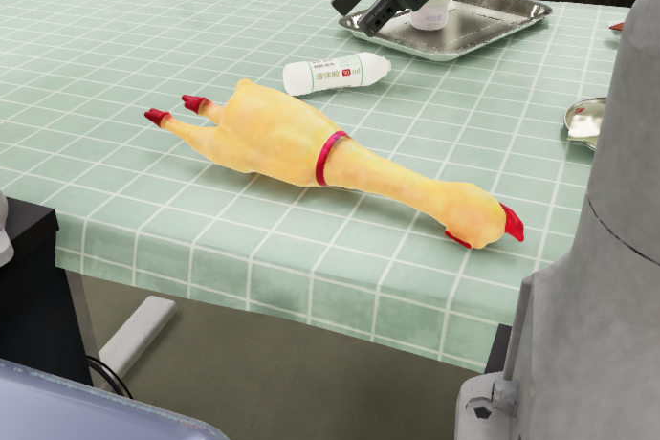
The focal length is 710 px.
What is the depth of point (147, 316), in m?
1.492
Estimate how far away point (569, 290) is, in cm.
28.3
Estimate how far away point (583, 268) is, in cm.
27.4
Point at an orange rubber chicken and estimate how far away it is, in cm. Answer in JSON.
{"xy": [272, 131], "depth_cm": 55.2}
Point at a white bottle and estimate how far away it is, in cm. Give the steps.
Position in the image: (312, 75)
Edge pixels: (283, 80), (385, 66)
Apparent size = sqrt((385 - 283)^2 + (80 - 66)^2) = 103 px
True size: about 11.0 cm
Depth = focal length * true size / apparent size = 710 * 11.0 / 103 = 75.8 cm
